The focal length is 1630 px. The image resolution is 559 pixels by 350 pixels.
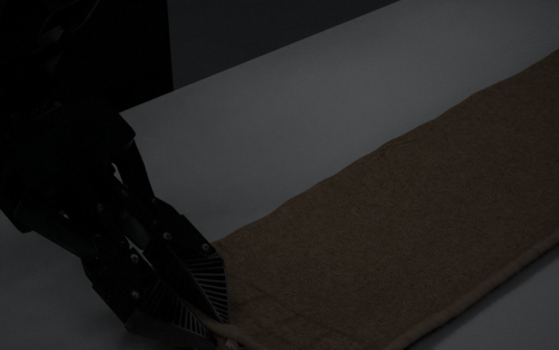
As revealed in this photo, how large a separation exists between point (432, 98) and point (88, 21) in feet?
1.872

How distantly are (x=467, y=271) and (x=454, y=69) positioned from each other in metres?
0.360

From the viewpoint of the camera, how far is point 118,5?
1.794 metres

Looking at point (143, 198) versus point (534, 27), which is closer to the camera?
point (143, 198)

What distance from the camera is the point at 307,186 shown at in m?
1.187

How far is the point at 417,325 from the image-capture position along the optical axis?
98.8 centimetres

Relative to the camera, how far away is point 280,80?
136.5cm

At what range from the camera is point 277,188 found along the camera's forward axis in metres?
1.185

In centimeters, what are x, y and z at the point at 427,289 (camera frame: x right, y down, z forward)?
(9.3, 7.2, 102.7)

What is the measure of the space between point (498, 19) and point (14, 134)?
628mm

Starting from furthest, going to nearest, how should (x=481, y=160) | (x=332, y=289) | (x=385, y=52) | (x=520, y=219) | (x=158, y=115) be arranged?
1. (x=385, y=52)
2. (x=158, y=115)
3. (x=481, y=160)
4. (x=520, y=219)
5. (x=332, y=289)

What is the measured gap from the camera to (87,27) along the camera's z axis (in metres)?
1.774

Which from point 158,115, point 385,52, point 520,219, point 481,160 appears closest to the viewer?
point 520,219

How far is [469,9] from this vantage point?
1.496 m

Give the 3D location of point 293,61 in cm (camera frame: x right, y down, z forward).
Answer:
(1.2, -9.8, 140.0)

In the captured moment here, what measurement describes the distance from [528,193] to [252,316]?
0.252 metres

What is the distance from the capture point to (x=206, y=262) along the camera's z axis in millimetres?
987

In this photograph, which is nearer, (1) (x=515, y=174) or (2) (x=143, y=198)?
(2) (x=143, y=198)

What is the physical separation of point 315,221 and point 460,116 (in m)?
0.191

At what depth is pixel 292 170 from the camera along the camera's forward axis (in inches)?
47.68

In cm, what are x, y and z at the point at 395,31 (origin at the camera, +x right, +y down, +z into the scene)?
(10.4, -12.8, 145.4)

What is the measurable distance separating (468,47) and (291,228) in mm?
385

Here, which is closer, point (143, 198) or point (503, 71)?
point (143, 198)
